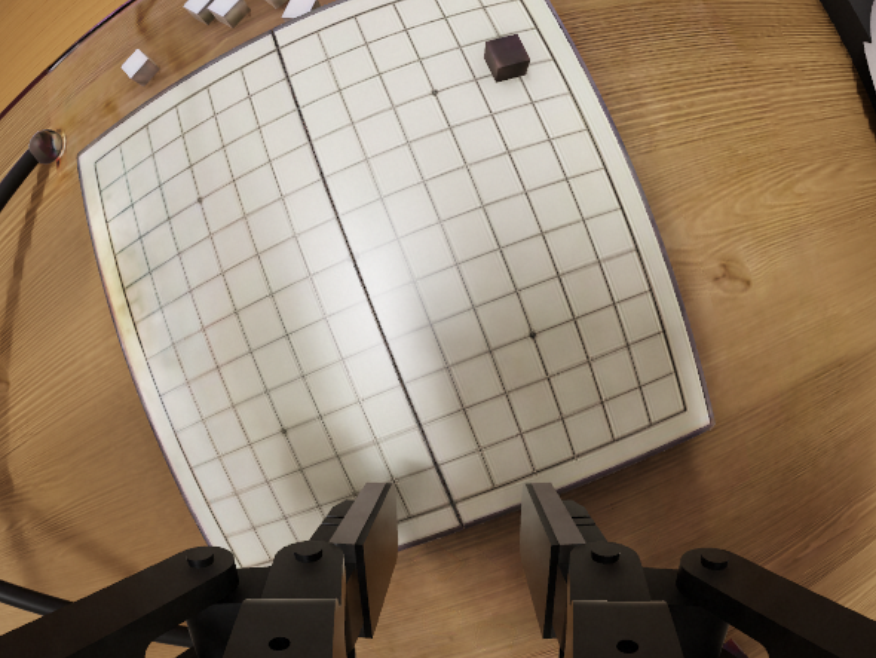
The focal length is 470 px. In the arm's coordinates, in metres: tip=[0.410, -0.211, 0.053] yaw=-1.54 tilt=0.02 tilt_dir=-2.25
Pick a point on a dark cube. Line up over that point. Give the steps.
Dark cube: pixel (502, 64)
Where the gripper would land: (457, 478)
Gap right in the image ≈ 0.013 m
Gap up in the image ≈ 0.129 m
Image right, in the arm's axes = (cos(yaw), sin(yaw)) = (cos(-1.54), sin(-1.54)) = (0.031, -1.000)
Image up, in the arm's axes = (-sin(yaw), cos(yaw)) = (1.000, 0.031)
Move = gap right × image right + gap up × image up = 0.013 × (0.031, -1.000) + 0.129 × (1.000, 0.031) = (0.129, -0.009) m
Goal = tip + move = (0.410, -0.211) + (0.129, -0.009) = (0.539, -0.220) m
Length of the move = √(0.129² + (-0.009)²) = 0.129 m
Lined up already (within 0.02 m)? 0.129 ≥ 0.02, so no
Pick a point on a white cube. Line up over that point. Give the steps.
White cube: pixel (226, 8)
Where the gripper would land: (457, 478)
Gap right in the image ≈ -0.092 m
Gap up in the image ≈ 0.177 m
Image right, in the arm's axes = (cos(yaw), sin(yaw)) = (cos(-1.54), sin(-1.54)) = (0.031, -1.000)
Image up, in the arm's axes = (-sin(yaw), cos(yaw)) = (1.000, 0.031)
Move = gap right × image right + gap up × image up = -0.092 × (0.031, -1.000) + 0.177 × (1.000, 0.031) = (0.174, 0.097) m
Goal = tip + move = (0.410, -0.211) + (0.174, 0.097) = (0.584, -0.114) m
Length of the move = √(0.174² + 0.097²) = 0.199 m
Lined up already (within 0.02 m)? 0.199 ≥ 0.02, so no
